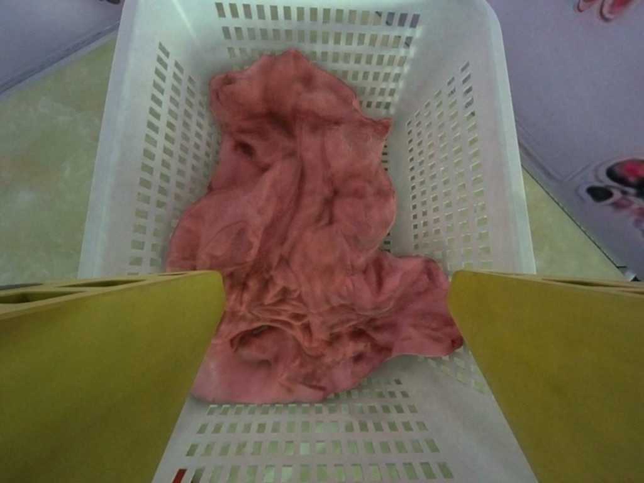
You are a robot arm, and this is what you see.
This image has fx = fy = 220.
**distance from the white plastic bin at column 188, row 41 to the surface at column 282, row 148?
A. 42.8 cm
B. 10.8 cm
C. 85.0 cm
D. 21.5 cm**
B

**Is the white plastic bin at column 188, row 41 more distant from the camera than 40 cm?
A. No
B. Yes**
A

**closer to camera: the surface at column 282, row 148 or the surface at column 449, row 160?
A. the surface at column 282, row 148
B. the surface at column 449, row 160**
B

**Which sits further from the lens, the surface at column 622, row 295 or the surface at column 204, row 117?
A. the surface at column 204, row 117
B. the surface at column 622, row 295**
A

